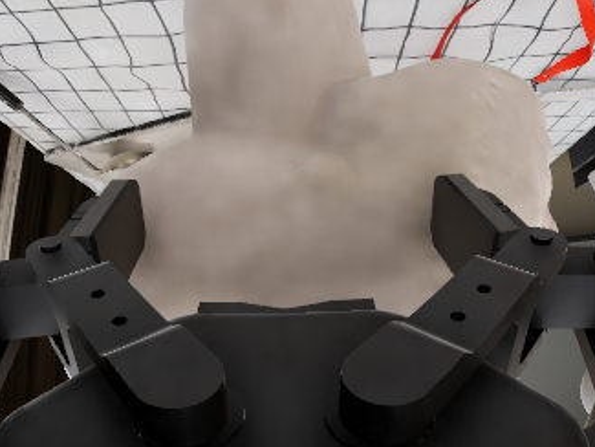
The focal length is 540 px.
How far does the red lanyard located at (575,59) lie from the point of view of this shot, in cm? 42.4 cm.
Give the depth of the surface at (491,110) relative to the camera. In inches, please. Roughly 6.9 in from the viewpoint.
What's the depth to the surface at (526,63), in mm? I'd say 445 mm.
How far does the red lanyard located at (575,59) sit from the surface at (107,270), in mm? Straight line: 464 mm.
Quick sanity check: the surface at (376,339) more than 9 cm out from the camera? no
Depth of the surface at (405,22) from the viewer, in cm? That's 37.9 cm.
